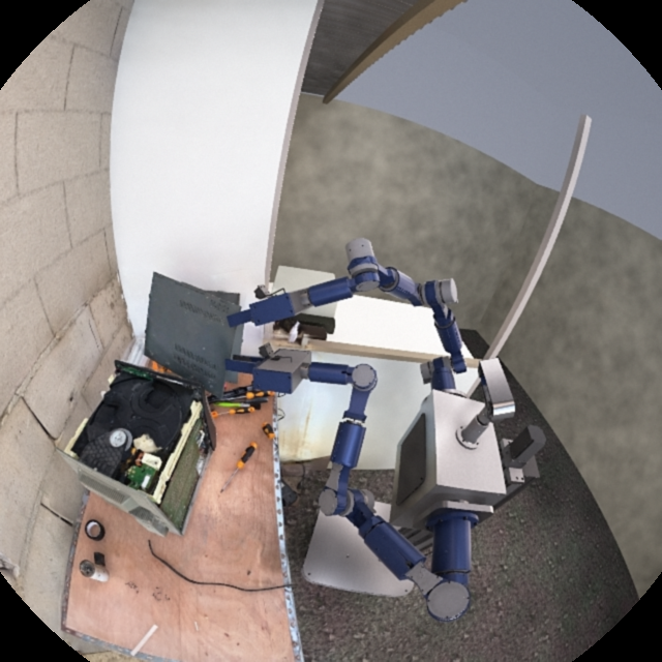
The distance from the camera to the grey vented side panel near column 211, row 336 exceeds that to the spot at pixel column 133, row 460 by 19.1 centimeters.
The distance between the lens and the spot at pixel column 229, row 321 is 60.4 centimeters.
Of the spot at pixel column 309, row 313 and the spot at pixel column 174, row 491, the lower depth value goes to the spot at pixel column 174, row 491.
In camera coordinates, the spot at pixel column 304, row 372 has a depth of 58.9 centimeters.
